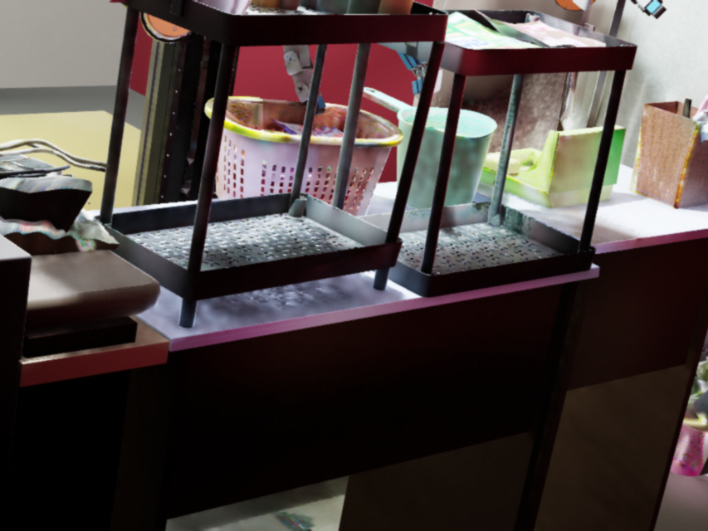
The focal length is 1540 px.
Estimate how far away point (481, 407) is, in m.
2.170
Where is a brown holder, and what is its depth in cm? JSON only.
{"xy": [659, 171], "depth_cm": 248.6}
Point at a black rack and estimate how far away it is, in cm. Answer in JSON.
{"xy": [196, 236], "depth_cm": 170.1}
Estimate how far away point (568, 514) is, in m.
2.795
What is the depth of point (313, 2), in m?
1.853
